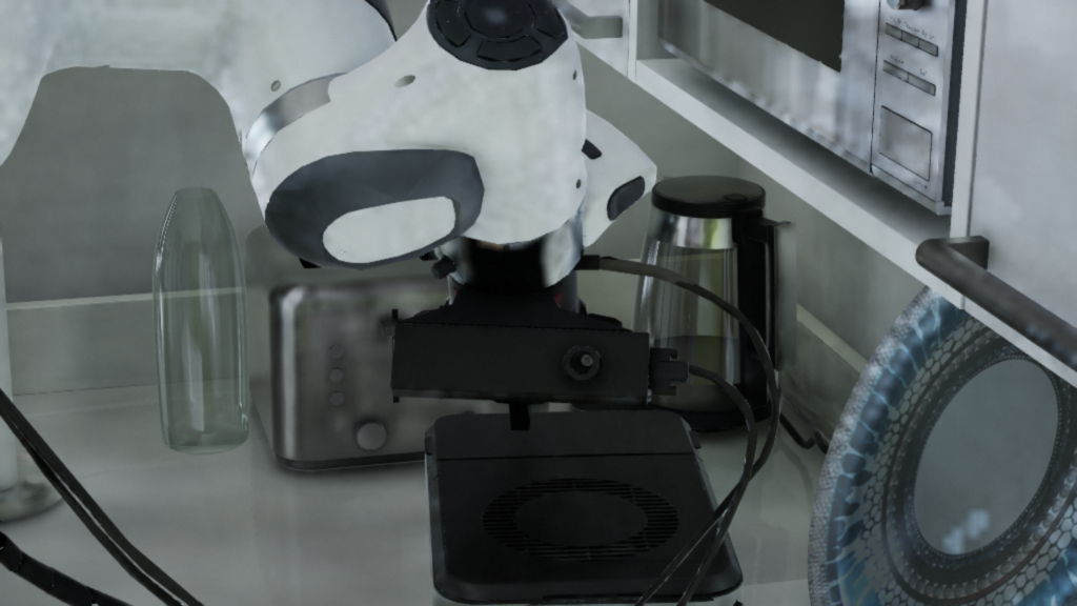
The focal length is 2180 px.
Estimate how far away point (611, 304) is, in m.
2.576
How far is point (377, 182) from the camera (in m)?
1.085
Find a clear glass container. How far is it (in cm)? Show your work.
Position in the image: (188, 344)
Endpoints: (195, 187), (205, 454)
Apparent size = sqrt((205 - 195)^2 + (454 - 187)^2) = 267 px
True size ≈ 27.6 cm
Depth = focal length * true size / apparent size = 2180 * 27.6 / 267 = 225.3 cm
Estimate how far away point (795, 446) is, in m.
2.298
